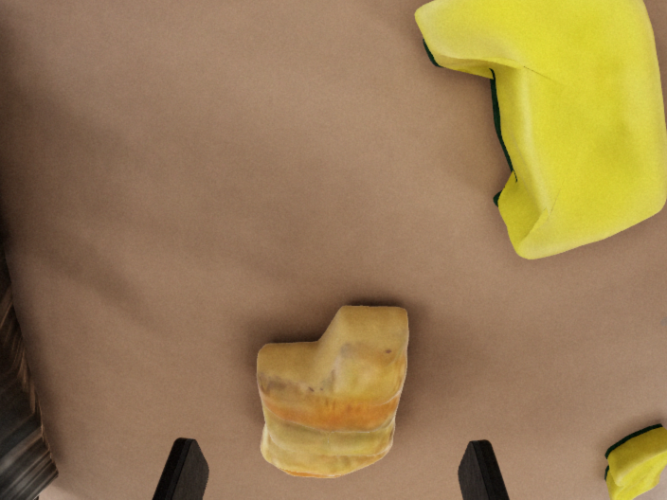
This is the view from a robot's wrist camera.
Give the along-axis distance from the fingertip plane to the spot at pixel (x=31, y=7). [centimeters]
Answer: 3.3 cm
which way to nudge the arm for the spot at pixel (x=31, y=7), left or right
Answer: left
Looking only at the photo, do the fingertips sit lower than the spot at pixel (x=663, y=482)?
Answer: no
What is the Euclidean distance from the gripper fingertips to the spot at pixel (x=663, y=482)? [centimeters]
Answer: 39.9 cm
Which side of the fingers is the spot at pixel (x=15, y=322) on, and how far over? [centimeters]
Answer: left by 16.4 cm
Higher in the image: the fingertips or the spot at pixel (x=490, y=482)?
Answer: the fingertips
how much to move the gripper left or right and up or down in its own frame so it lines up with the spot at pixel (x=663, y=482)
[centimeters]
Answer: right by 33.3 cm, down by 21.9 cm
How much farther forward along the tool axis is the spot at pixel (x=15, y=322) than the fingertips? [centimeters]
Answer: 2.7 cm
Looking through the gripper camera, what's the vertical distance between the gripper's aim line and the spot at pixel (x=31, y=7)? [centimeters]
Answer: up by 14.9 cm
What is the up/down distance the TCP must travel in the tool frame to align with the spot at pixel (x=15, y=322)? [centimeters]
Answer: up by 1.1 cm
